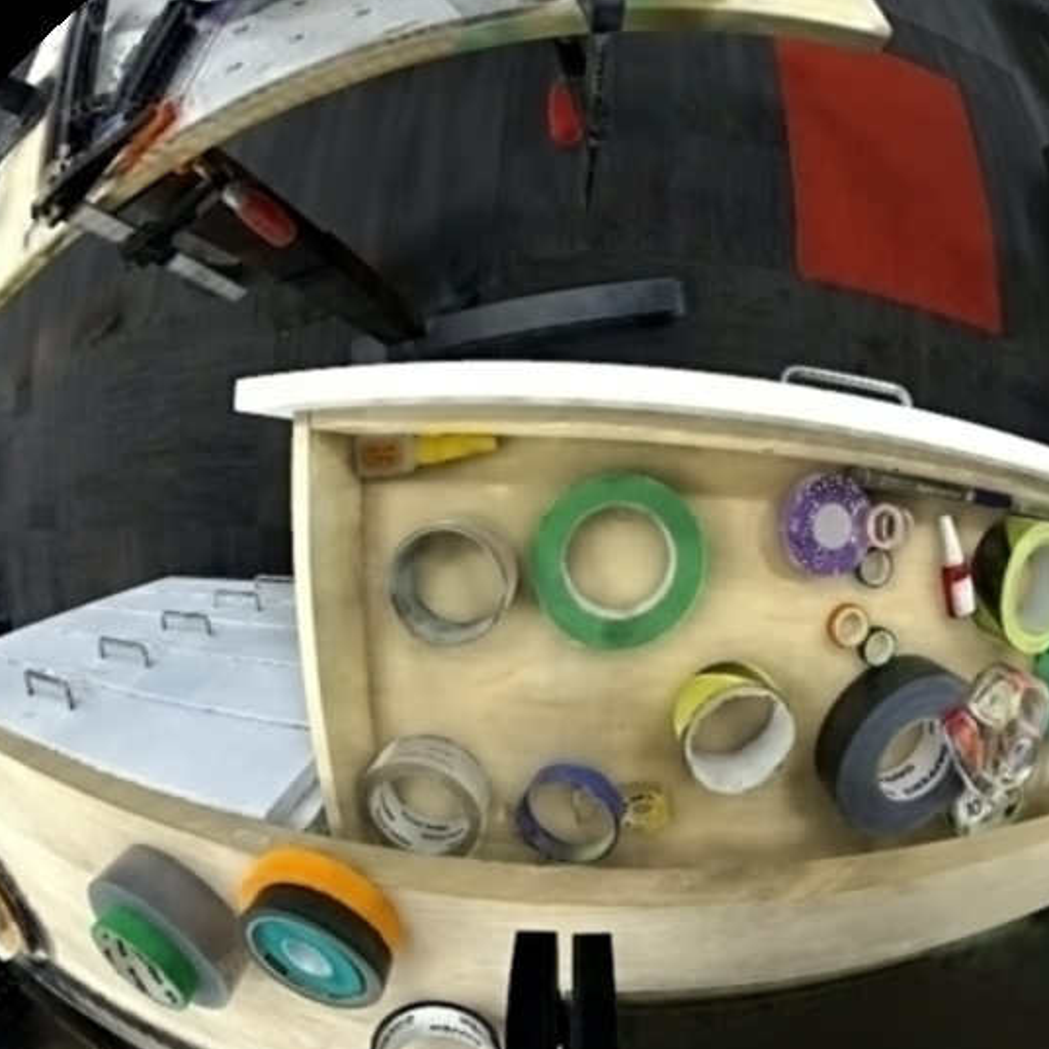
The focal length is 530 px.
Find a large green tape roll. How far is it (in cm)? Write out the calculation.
Pixel: (690, 575)
Edges: (556, 623), (681, 498)
Span in pixels = sqrt((681 - 556)^2 + (623 - 498)^2) = 177 px
Real span: about 11.8 cm
Depth = focal length * real span / span in pixels = 530 * 11.8 / 177 = 35.3 cm
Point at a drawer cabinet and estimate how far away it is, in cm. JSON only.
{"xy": [251, 751], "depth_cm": 38.5}
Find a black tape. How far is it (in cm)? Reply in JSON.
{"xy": [930, 780], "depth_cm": 36.3}
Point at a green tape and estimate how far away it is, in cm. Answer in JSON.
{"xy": [125, 938], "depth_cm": 20.8}
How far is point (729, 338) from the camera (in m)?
0.992
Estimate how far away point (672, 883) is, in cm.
28.2
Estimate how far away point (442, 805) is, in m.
0.425
